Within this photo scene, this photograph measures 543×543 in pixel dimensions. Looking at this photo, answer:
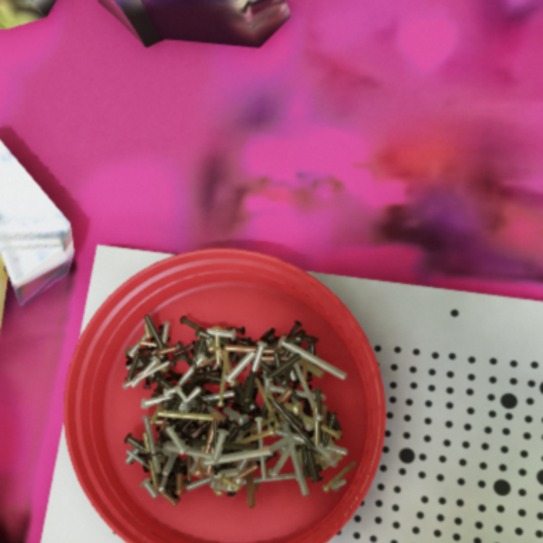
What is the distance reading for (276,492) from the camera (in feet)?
1.03

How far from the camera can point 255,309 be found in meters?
0.34

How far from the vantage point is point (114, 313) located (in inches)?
12.98

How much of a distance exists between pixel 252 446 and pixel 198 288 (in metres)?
0.08

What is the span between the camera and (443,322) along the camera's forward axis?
1.057 feet

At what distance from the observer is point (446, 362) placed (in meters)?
0.32

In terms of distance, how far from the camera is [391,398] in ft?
1.04

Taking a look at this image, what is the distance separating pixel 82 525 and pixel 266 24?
25.7 cm

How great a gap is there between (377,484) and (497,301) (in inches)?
3.50

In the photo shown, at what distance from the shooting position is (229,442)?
0.30m

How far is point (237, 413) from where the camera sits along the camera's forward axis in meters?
0.32

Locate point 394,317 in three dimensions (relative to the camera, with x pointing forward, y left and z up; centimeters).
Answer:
(32.7, -5.1, -2.0)

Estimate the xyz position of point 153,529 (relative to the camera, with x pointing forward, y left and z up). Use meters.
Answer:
(0.309, 0.050, -0.109)

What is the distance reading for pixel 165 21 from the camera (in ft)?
1.28

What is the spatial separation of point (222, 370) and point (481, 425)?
0.11 m

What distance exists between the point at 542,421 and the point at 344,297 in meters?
0.09

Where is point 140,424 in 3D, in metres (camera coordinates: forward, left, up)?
(0.333, 0.059, -0.069)
